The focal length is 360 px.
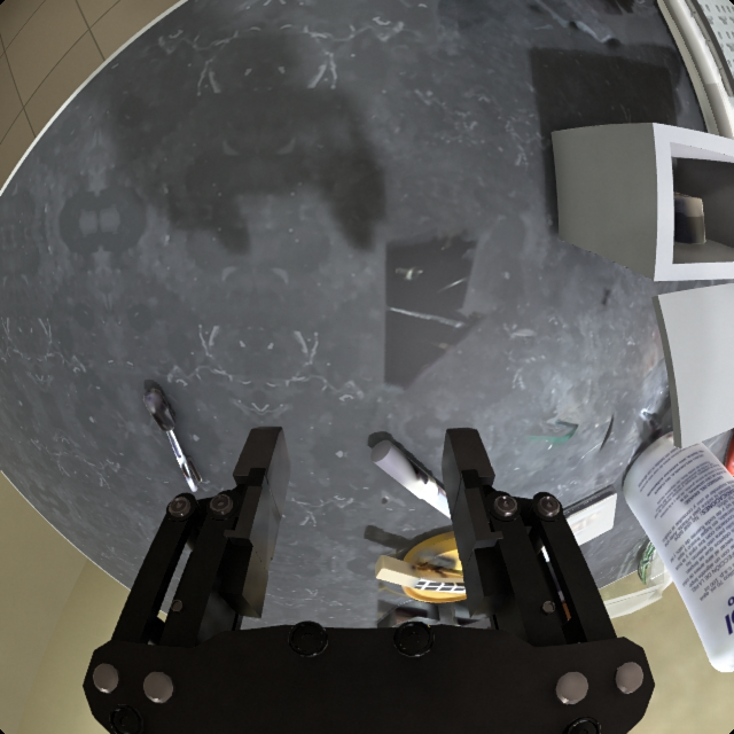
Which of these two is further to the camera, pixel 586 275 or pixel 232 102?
pixel 586 275

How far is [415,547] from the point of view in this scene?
0.853 feet

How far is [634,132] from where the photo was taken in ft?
0.245

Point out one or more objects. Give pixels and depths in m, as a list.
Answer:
- slim screwdriver (162, 412): 0.185 m

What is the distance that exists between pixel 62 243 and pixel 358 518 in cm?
26.9

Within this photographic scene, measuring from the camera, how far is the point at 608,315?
6.62 inches

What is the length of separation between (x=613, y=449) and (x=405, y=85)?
0.875ft

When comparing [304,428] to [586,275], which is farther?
[304,428]

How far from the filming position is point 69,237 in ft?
0.468

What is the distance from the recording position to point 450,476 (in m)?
0.087

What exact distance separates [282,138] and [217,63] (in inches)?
2.07

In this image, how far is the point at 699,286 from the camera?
155 millimetres

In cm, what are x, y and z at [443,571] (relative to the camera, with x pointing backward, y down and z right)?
(-25.6, 16.9, 6.3)

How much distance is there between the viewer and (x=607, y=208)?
0.343 feet

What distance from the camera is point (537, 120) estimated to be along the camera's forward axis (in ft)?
0.401

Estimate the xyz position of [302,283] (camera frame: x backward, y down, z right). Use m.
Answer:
(-0.162, -0.039, -0.030)

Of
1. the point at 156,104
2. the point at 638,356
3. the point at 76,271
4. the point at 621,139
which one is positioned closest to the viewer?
the point at 621,139

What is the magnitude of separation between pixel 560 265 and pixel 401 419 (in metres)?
0.120
